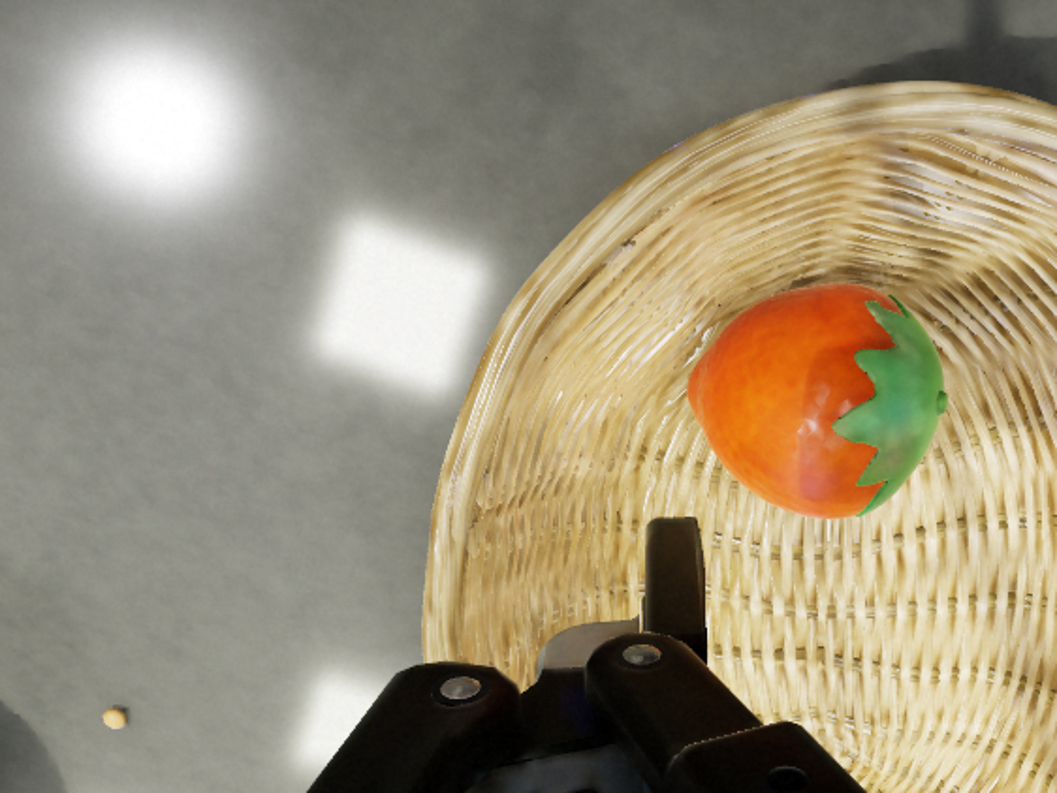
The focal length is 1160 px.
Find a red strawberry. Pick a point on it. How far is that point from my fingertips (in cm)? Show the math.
Where the fingertips would meet: at (890, 562), depth ≈ 16.8 cm
Red strawberry: at (841, 356), depth ≈ 20.4 cm
Ahead = object depth - fingertip depth = 20.4 - 16.8 = 3.6 cm
Right of the fingertips ≈ 0.0 cm
Down from the fingertips ≈ -3.6 cm
Total distance = √(ahead² + right² + down²) = √(3.6² + 0.0² + (-3.6)²) = 5.1 cm
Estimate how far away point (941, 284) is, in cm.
23.2
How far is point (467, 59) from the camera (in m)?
0.227
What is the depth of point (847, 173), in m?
0.196
